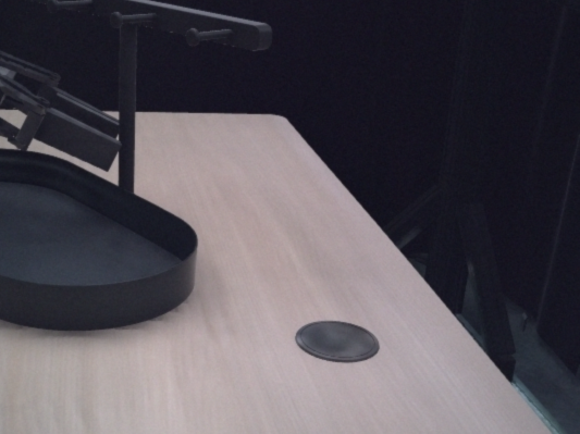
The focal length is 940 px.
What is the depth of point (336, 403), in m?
0.506
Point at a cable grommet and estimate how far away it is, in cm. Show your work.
Location: (317, 344)
Edge pixels: (295, 337), (379, 345)
Span in pixels = sqrt((379 - 295)^2 + (345 - 337)^2) = 84 px
Real span ≈ 5.1 cm
Distance from the camera = focal length * real span / span in pixels = 940 * 5.1 / 84 = 57.1 cm
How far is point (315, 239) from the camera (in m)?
0.729
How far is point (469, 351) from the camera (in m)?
0.571
